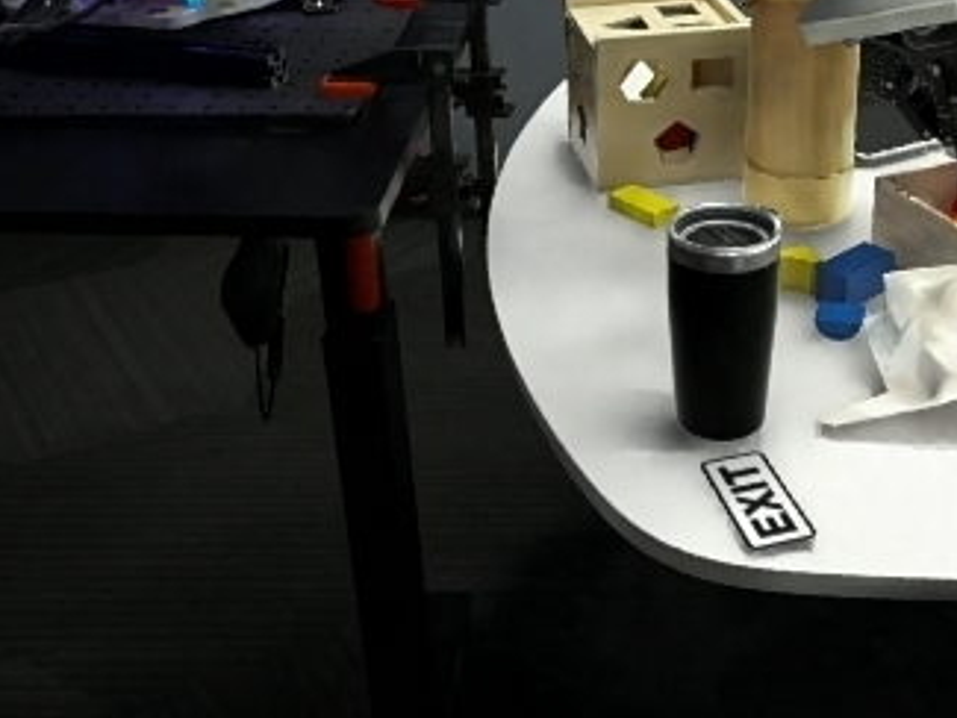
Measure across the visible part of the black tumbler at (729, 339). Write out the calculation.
Actual span ≈ 6.5 cm
Endpoints: (671, 339), (774, 339)
Apparent span = 774 - 671 = 103 px
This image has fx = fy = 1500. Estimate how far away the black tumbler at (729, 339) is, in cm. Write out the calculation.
Depth = focal length · actual span / apparent span = 1500 · 6.5 / 103 = 94.7 cm
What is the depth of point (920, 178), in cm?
121.4
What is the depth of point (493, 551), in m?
2.092
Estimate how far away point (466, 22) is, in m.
1.304
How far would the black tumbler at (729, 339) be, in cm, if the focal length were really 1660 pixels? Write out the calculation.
Depth = focal length · actual span / apparent span = 1660 · 6.5 / 103 = 104.8 cm
